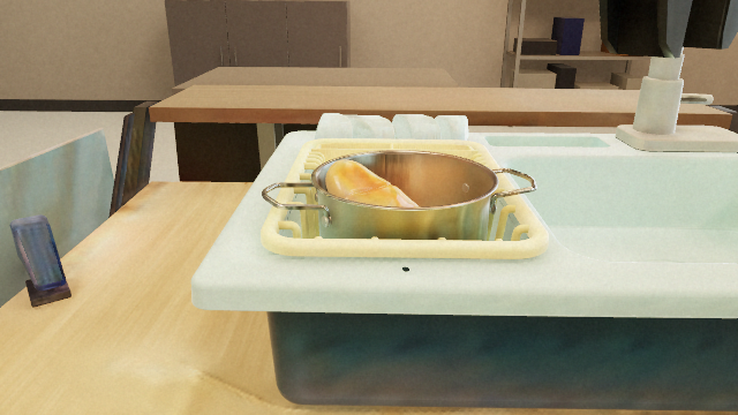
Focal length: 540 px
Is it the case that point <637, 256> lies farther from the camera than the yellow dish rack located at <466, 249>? Yes
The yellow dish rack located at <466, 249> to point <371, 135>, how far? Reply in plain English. The distance is about 20.2 centimetres.
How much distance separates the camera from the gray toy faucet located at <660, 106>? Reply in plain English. Approximately 41.1 centimetres.
